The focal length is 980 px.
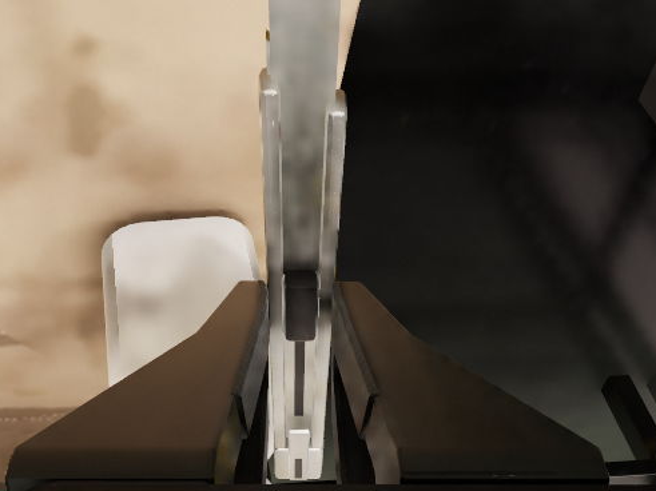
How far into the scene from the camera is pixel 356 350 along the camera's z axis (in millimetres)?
129

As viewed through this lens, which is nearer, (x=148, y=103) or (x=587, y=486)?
(x=587, y=486)

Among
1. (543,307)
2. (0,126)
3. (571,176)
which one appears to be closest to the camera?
(0,126)

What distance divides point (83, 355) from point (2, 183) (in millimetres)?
99

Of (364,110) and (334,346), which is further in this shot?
(364,110)

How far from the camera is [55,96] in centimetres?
32.0

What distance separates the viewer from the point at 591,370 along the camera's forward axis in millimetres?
1422

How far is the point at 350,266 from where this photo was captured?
3.794 ft

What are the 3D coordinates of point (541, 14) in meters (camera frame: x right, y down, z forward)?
(0.209, -0.227, 0.966)

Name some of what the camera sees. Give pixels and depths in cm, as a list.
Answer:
- silver craft knife (309, 36): 11.7 cm

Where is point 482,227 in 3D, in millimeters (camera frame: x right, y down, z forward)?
(182, -21, 1161)

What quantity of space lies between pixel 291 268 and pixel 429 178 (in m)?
0.93

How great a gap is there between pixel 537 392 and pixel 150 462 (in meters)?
1.39

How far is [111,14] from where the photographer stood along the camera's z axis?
0.997 feet

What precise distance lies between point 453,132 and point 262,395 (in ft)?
2.99

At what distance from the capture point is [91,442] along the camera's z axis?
98mm

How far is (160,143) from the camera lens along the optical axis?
1.124ft

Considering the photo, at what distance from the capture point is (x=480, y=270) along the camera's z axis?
3.982 feet
